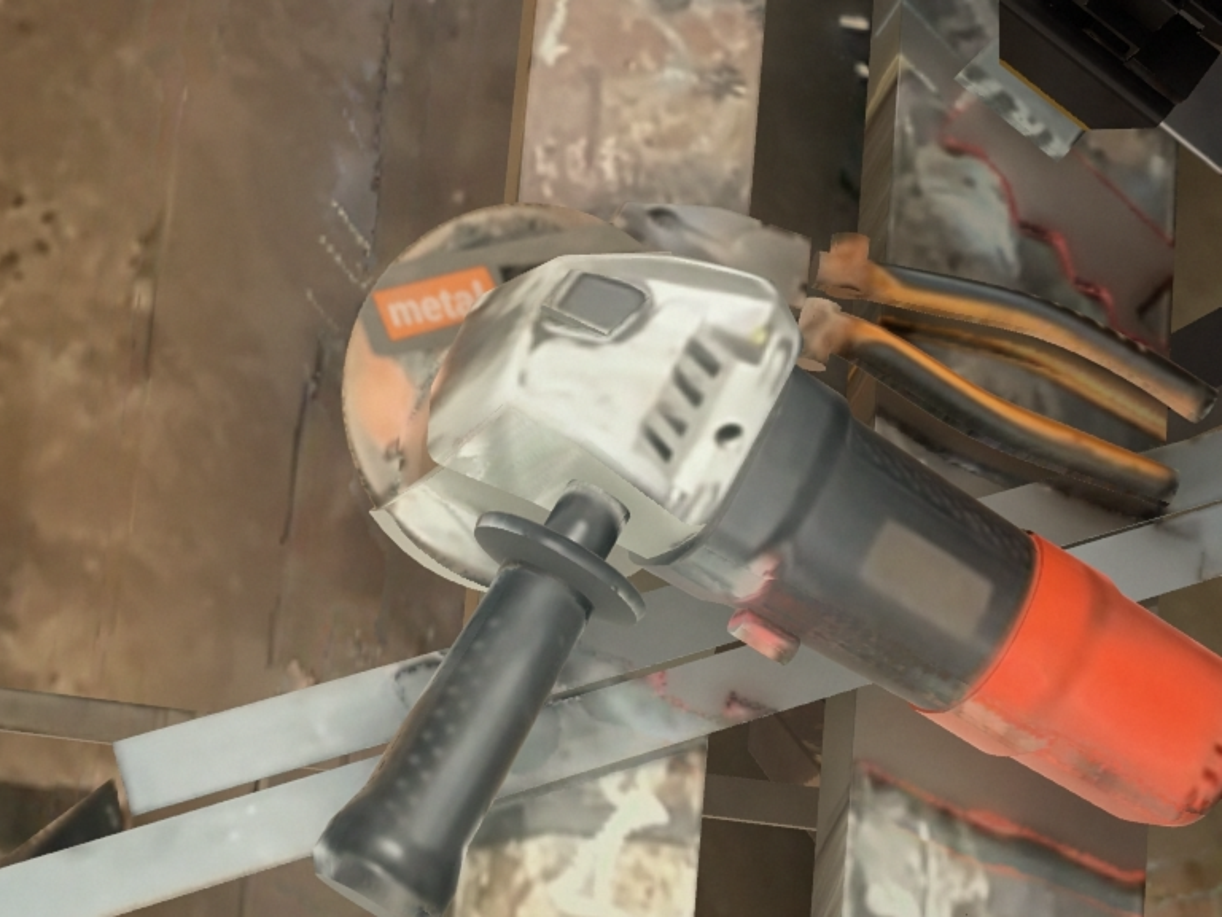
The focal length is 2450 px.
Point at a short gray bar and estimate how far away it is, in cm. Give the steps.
Location: (151, 784)
Edge pixels: (281, 695), (301, 767)
Span in the image = sqrt((301 - 281)^2 + (767 - 695)^2) = 75 px
True span: about 2.2 cm
Depth = focal length * true span / span in the image = 2450 * 2.2 / 75 = 71.9 cm
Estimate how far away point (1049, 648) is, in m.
0.693
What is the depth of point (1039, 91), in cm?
74.6
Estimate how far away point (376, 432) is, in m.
0.726
